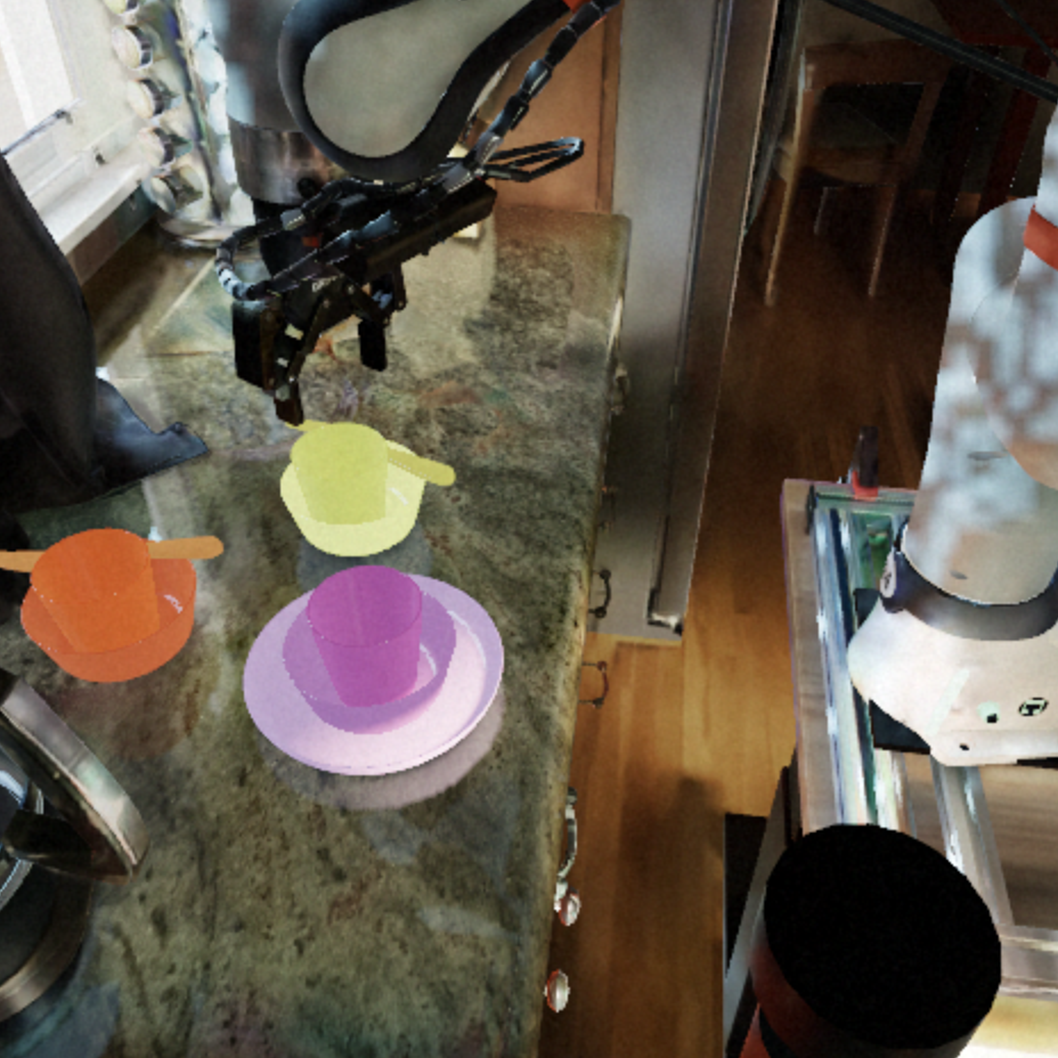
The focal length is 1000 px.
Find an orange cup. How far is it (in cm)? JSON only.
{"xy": [112, 603], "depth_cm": 68.5}
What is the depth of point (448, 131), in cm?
51.4
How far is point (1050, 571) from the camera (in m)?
0.725
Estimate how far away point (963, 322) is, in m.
0.669
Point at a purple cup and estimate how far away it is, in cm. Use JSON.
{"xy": [356, 614], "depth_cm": 72.6}
